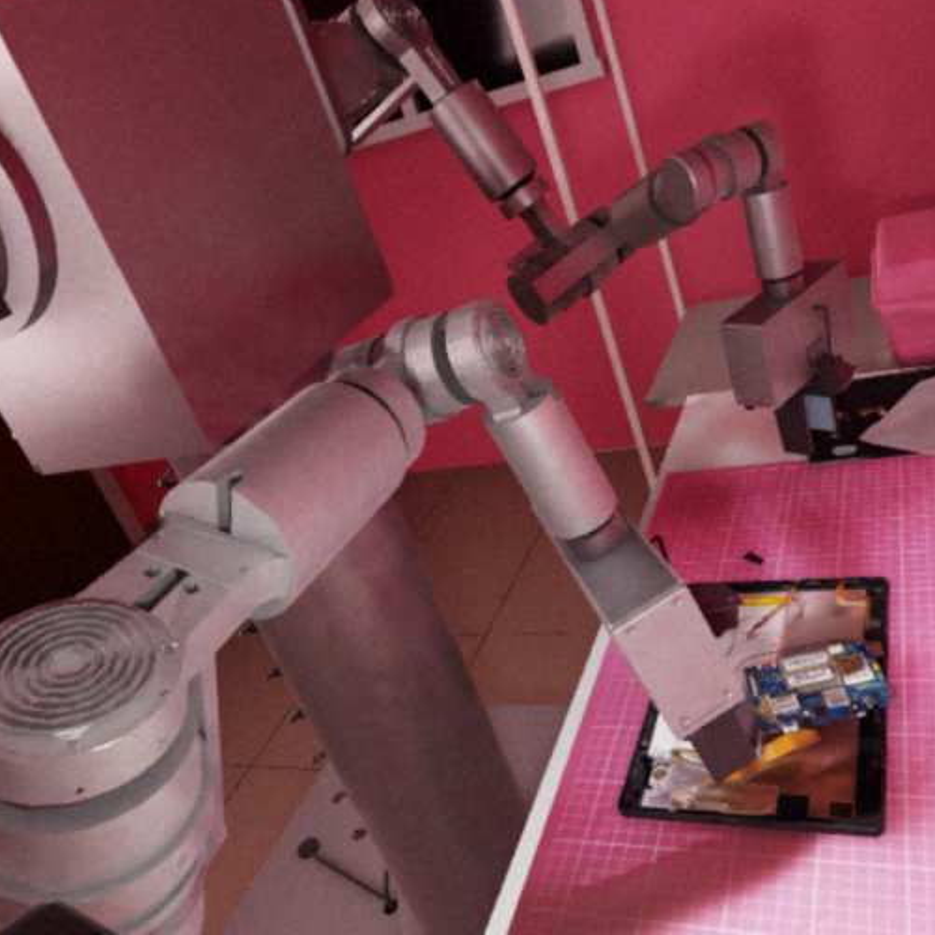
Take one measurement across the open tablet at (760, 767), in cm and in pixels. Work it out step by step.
Real size ≈ 17.0 cm
Opposite edges: (631, 763), (886, 771)
Size in pixels = sqrt((886 - 631)^2 + (771 - 763)^2) = 255 px
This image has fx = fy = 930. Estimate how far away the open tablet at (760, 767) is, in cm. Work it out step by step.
Distance = focal length * real size / size in pixels = 930 * 17.0 / 255 = 62.0 cm
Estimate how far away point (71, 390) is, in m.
0.634
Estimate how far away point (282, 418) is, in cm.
37.8
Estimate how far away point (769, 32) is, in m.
2.068
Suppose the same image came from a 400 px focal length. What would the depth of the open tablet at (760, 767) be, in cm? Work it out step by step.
Distance = focal length * real size / size in pixels = 400 * 17.0 / 255 = 26.7 cm
